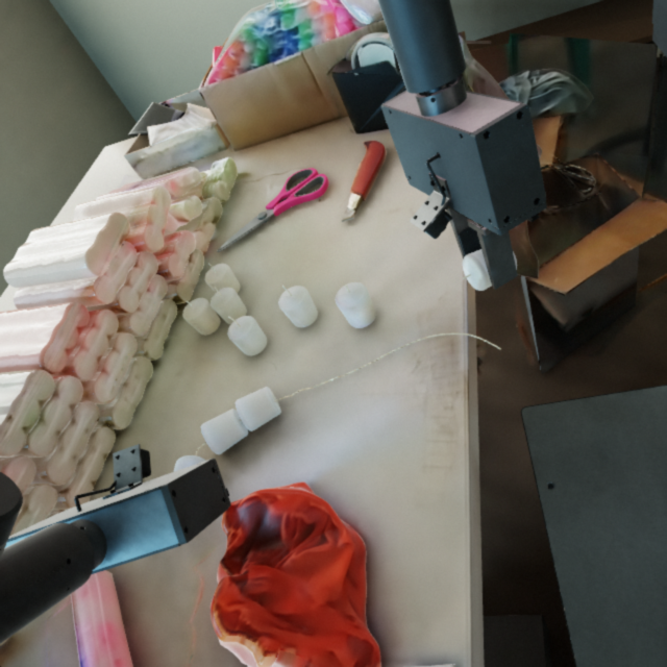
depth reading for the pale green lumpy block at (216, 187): 89 cm.
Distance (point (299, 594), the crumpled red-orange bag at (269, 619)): 3 cm.
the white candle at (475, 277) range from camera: 50 cm.
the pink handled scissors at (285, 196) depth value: 83 cm.
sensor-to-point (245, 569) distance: 42 cm.
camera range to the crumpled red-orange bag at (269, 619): 38 cm.
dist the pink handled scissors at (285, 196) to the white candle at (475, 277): 43 cm.
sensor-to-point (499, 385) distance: 134 cm.
